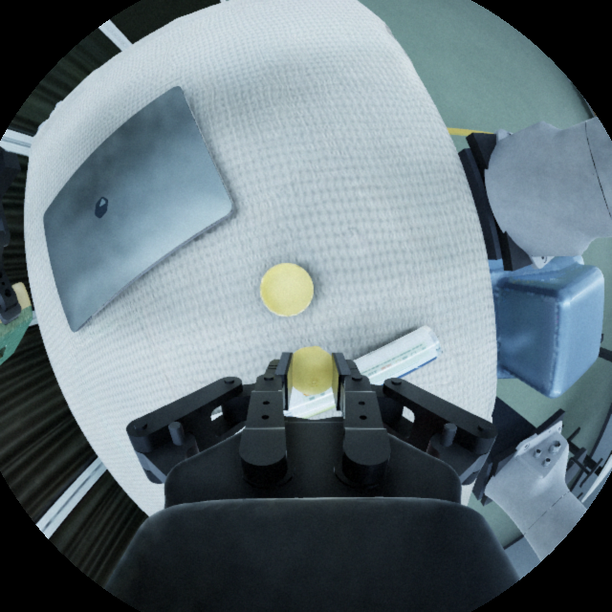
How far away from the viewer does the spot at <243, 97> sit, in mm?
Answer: 192 mm.
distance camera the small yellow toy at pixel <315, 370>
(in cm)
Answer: 13.8 cm.
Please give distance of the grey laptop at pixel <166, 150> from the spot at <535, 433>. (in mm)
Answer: 714 mm.
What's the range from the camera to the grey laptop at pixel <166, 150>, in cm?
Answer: 18.8 cm.
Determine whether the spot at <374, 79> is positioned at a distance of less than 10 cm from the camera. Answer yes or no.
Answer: No.
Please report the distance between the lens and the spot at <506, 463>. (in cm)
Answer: 25.7 cm.
